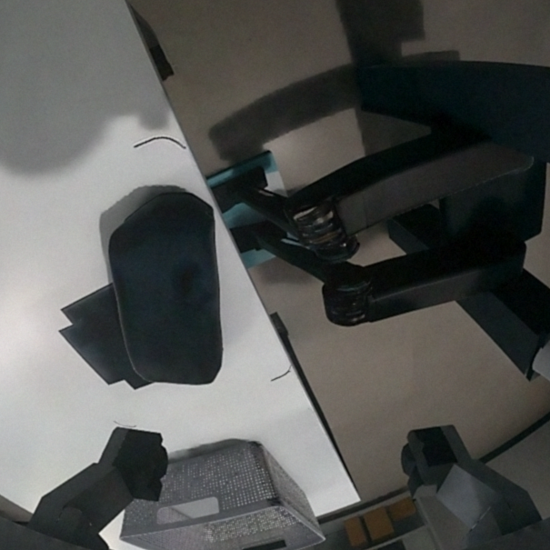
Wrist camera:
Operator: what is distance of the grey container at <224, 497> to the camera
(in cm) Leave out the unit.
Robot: 42.5
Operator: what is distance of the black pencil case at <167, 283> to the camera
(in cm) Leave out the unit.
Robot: 26.5
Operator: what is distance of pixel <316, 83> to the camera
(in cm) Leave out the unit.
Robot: 93.0
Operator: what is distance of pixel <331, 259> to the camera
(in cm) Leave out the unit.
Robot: 63.3
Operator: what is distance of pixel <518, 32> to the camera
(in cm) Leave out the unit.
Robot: 88.9
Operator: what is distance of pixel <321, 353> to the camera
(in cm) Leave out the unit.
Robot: 151.5
